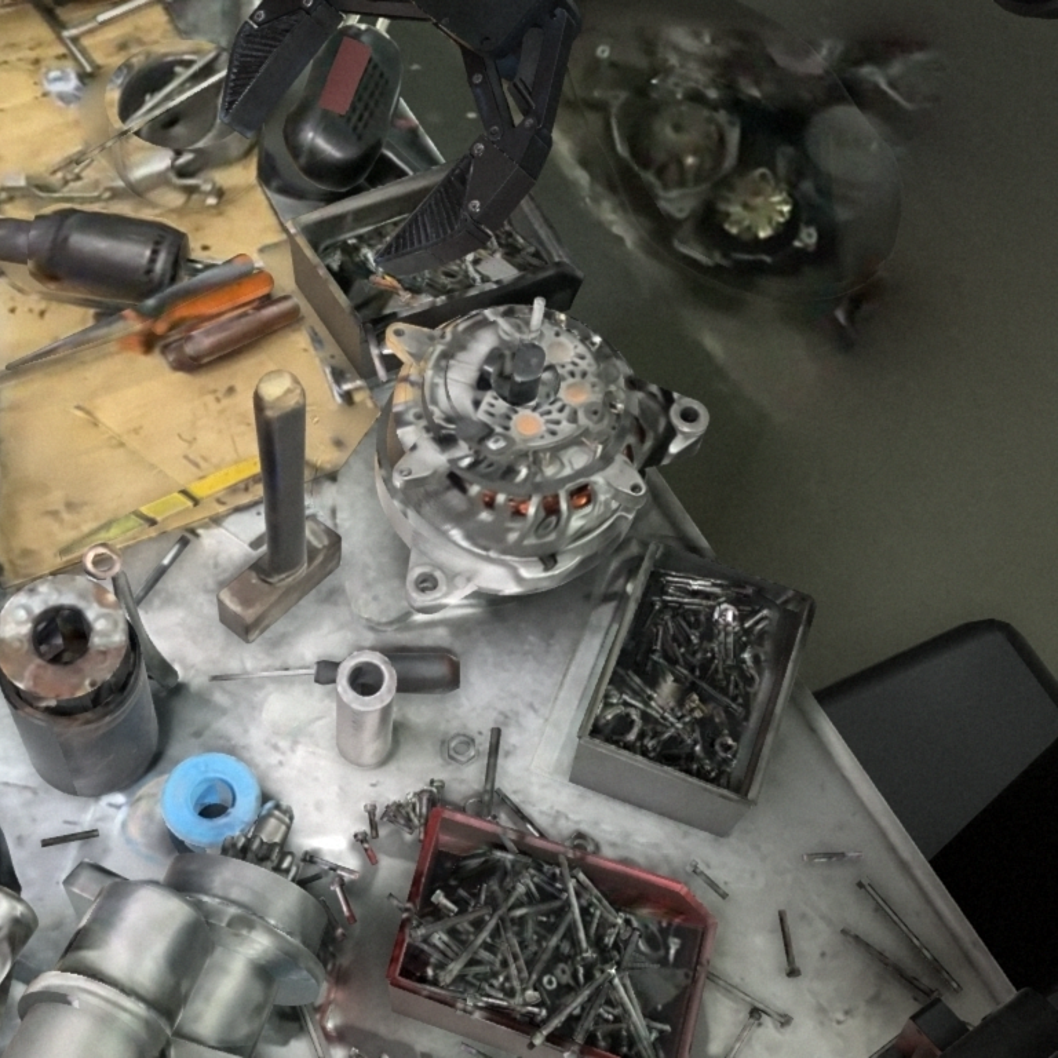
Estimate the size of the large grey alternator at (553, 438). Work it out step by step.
Actual size ≈ 18.8 cm
Edge pixels: (374, 476), (705, 407)
Apparent size = √((705 - 374)² + (476 - 407)²) = 338 px
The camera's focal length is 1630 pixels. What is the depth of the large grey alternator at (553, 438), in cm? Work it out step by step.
Distance from the camera = focal length × actual size / apparent size = 1630 × 18.8 / 338 = 90.7 cm
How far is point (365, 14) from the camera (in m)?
0.757
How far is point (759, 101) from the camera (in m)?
2.160
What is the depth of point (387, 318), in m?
1.016
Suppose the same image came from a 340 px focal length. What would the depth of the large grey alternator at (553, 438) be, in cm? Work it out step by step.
Distance from the camera = focal length × actual size / apparent size = 340 × 18.8 / 338 = 18.9 cm
